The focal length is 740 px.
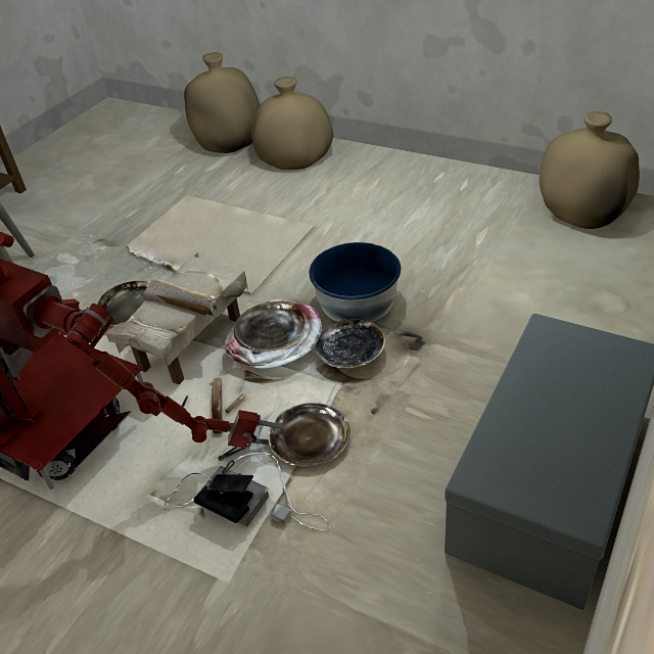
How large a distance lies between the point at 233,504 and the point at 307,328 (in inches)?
37.04

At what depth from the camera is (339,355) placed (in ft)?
10.579

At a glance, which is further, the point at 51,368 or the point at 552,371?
the point at 51,368

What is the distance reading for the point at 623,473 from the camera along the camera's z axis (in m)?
2.250

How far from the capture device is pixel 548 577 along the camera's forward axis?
7.530 feet

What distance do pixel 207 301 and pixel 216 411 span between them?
468 millimetres

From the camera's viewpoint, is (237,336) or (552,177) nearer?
(237,336)

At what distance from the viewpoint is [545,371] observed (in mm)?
2592

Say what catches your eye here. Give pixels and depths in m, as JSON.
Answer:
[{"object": "metallic plate", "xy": [269, 319], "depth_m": 3.380}, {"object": "blue tub", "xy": [365, 272], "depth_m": 3.629}, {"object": "phone", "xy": [218, 484], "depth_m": 2.655}, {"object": "cloth-covered bench", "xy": [204, 282], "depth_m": 3.316}]

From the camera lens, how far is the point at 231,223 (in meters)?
4.115

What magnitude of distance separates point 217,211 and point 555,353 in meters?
2.265

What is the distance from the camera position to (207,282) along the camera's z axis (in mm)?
3314

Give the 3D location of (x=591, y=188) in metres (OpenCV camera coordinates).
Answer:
(1.288, -0.675, 3.589)

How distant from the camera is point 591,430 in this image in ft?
7.811

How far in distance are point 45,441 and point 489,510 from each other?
62.72 inches

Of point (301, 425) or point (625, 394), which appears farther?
point (301, 425)

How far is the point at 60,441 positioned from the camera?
8.783 feet

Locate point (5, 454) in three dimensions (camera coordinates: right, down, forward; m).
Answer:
(-1.163, 0.460, 2.663)
